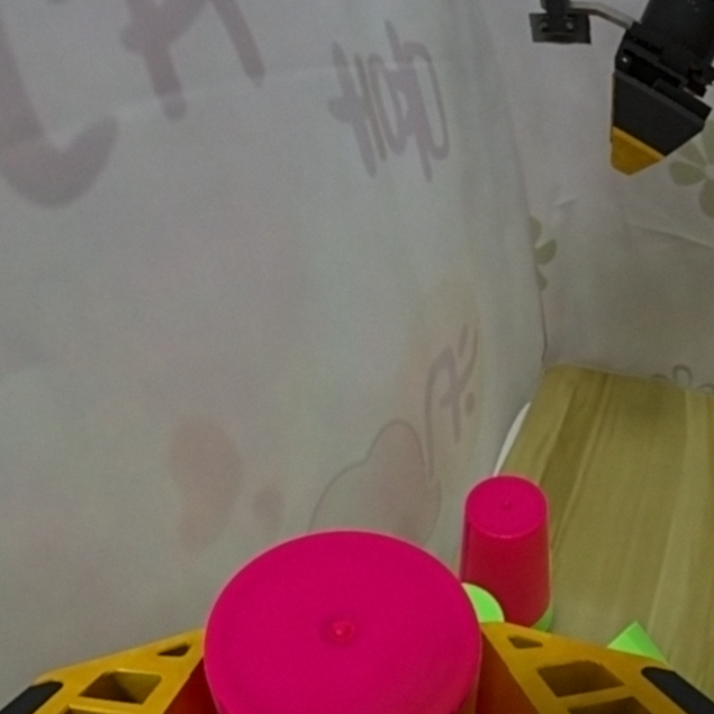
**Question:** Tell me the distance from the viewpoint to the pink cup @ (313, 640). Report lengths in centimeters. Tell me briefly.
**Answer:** 6.2 cm, roughly.

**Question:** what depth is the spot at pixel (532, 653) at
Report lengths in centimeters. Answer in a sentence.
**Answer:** It's about 6.6 cm away.

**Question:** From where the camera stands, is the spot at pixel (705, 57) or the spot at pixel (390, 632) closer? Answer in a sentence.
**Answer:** The spot at pixel (390, 632) is the nearer one.

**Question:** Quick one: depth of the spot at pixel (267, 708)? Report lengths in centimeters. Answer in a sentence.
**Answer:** It's roughly 5.2 cm from the lens.

